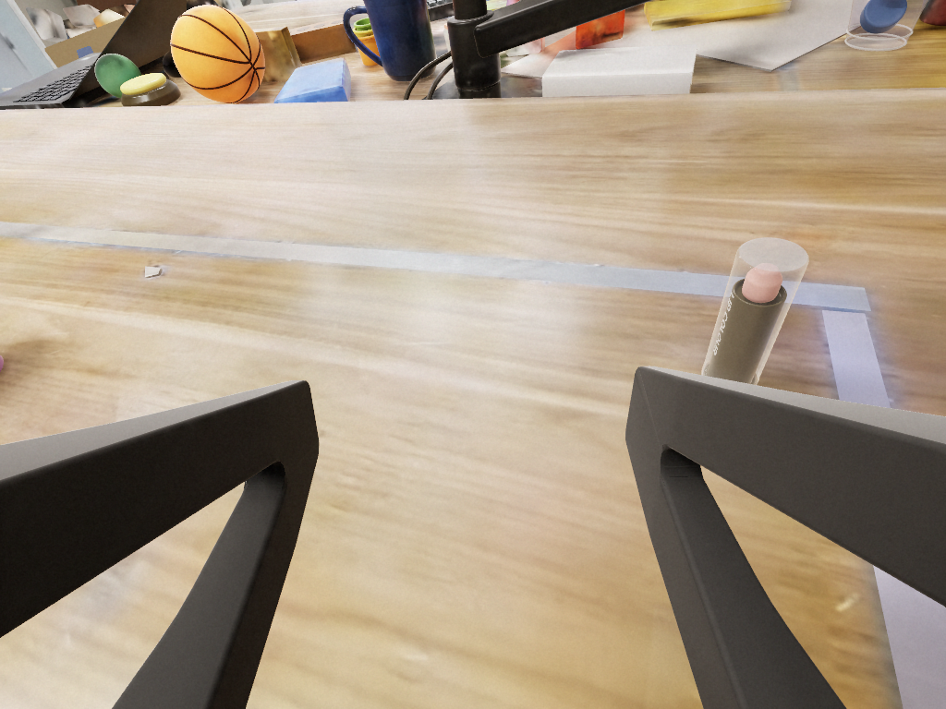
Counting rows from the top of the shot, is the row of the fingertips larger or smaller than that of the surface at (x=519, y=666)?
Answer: Smaller.
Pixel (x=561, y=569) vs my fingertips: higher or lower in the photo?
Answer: Lower.
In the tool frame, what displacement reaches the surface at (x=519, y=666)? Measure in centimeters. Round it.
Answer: Right: 2 centimeters, down: 11 centimeters, forward: 2 centimeters.
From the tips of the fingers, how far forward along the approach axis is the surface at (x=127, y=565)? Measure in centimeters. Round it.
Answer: About 7 centimeters.
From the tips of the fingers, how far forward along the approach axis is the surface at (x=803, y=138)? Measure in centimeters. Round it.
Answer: About 30 centimeters.
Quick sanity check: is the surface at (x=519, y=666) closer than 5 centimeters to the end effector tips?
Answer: No.
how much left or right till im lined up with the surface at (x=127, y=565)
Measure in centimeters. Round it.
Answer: Left: 14 centimeters.
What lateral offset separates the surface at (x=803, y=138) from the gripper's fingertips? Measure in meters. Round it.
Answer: Right: 0.23 meters.
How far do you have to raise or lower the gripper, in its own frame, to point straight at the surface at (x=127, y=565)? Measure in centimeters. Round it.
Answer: Down: 12 centimeters.
